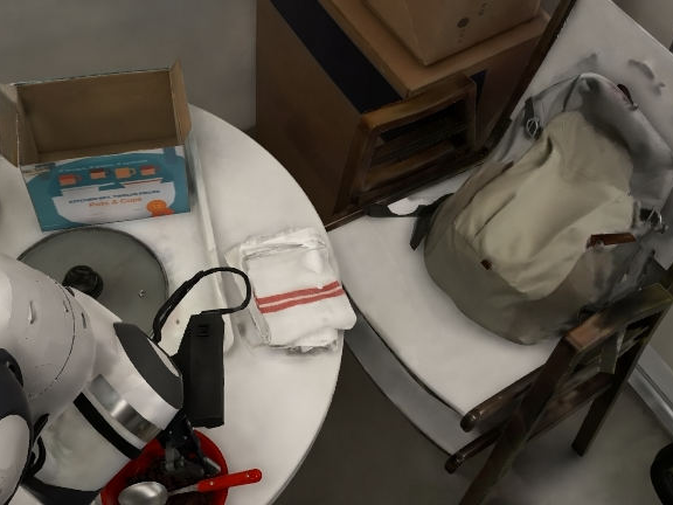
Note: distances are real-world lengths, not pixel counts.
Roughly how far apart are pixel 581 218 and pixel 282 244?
1.603ft

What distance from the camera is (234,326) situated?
59.96 inches

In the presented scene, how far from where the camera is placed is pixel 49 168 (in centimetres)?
147.6

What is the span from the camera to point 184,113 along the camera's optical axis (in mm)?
1510

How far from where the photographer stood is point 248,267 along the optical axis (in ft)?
4.94

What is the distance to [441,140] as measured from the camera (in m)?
1.98

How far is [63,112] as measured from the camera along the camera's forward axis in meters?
1.60

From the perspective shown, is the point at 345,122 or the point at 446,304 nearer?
the point at 446,304

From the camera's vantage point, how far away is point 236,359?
1.49 meters

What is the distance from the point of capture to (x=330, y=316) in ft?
4.94

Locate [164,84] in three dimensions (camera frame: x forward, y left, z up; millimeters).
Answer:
(1603, 269, 261)

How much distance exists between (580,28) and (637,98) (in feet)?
0.52

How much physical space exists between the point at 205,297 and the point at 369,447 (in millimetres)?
824

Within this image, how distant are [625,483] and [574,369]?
0.76 m

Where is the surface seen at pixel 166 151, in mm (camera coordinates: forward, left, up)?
(1500, 248, 147)

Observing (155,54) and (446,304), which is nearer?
(446,304)

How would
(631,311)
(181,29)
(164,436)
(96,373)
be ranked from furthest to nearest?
(181,29) > (631,311) > (164,436) > (96,373)
